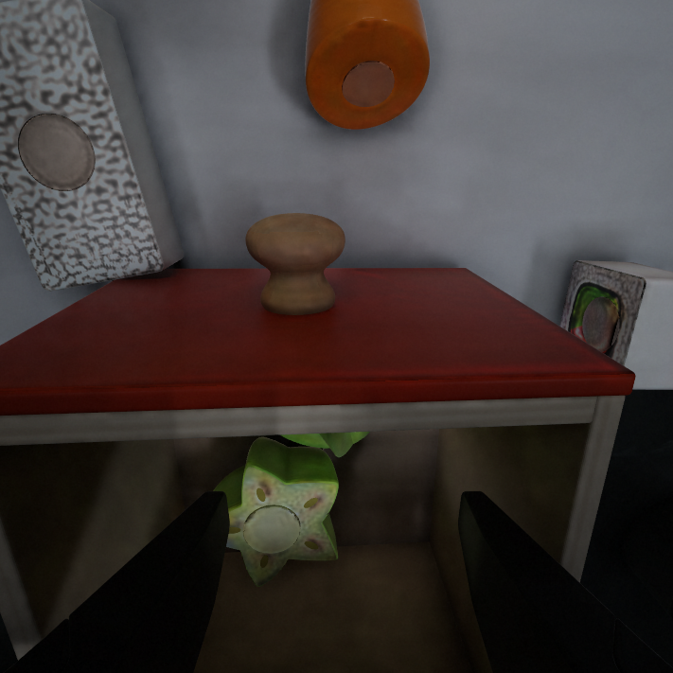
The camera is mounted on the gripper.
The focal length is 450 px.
> Depth order question: does the green star-shaped toy at [272, 475] come after the white block at [79, 167] going away from the camera? Return a boolean.
true
> What is the true 3D distance from the green star-shaped toy at [272, 475] to the spot at [33, 60], in millimetres?
131 millimeters
> how far between the white block at [79, 167] and the spot at [298, 583]
Measure in millimetres.
163 millimeters
> Quick one: the spot at [33, 60] nearer the lens than the spot at [298, 583]? Return a boolean.
true
> Report the depth value at the spot at [184, 300]. Measure in millimetres.
116 millimeters
> How far from the camera would you say the spot at [672, 95] is, in millimetres?
145 millimeters
